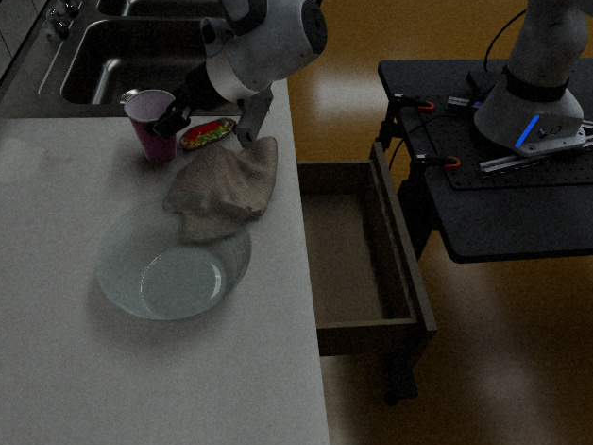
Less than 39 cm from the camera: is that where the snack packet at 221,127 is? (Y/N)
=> N
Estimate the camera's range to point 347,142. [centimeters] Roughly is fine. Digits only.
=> 220
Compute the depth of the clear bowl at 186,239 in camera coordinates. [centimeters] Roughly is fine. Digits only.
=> 74
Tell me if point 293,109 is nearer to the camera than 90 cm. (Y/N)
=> N
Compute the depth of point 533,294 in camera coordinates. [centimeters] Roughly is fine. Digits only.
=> 174
